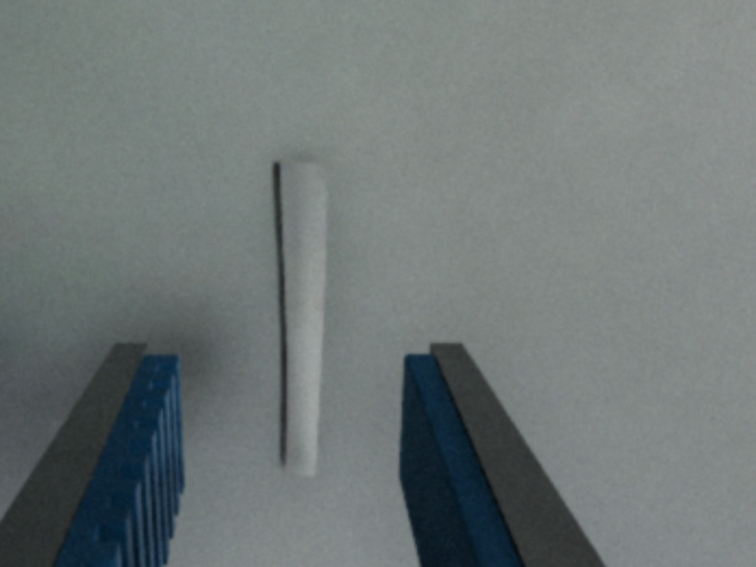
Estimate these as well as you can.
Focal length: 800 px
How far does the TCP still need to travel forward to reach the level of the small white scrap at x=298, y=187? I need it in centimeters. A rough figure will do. Close to 3cm.
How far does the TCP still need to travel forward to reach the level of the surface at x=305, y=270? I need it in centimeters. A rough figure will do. Close to 3cm.
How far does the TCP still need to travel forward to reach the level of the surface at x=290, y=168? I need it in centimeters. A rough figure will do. Close to 3cm.
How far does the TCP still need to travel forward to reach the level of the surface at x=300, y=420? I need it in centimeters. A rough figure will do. Close to 3cm.
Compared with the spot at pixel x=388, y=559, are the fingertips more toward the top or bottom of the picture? The fingertips are closer to the top edge than the spot at pixel x=388, y=559.
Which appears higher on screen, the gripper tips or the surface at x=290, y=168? In the image, the surface at x=290, y=168 appears higher than the gripper tips.
